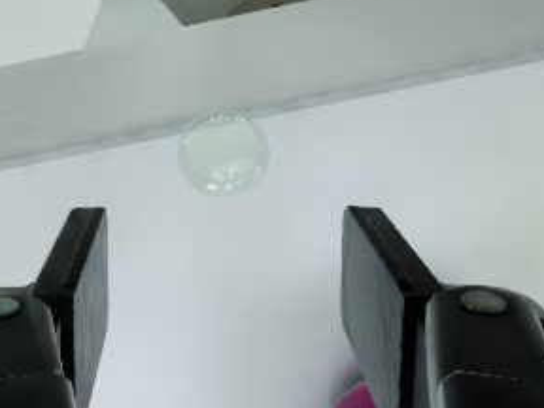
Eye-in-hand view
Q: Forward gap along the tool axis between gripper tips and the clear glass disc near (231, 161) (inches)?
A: 0.9 inches.
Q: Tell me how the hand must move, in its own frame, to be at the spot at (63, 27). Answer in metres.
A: Left: 0.069 metres, up: 0.020 metres, forward: 0.248 metres.
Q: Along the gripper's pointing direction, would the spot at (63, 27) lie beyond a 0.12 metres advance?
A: Yes.
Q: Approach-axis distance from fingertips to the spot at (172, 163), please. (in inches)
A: 1.3 inches.
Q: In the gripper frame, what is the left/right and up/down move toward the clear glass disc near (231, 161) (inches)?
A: Right: 0.1 inches, up: 0.5 inches.
